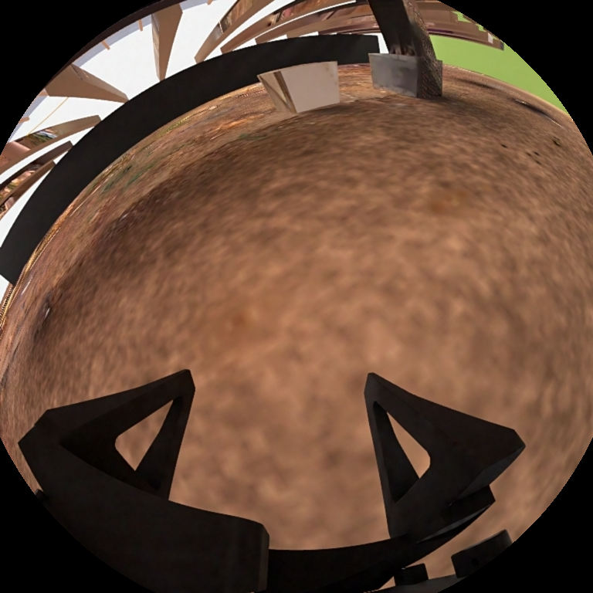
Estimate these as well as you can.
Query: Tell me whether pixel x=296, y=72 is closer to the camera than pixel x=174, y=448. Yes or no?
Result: No.
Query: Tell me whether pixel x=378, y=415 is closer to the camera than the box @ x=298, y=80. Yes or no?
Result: Yes.
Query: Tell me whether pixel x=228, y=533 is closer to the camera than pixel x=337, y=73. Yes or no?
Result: Yes.
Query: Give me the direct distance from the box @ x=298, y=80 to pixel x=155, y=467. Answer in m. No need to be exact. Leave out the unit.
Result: 0.96
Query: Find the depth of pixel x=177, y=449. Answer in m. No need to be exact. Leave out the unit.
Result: 0.08
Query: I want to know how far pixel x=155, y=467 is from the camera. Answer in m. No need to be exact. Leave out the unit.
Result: 0.06
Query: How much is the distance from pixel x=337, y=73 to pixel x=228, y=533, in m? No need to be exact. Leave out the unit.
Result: 1.04
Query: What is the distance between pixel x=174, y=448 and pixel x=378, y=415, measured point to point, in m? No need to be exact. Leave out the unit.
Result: 0.09
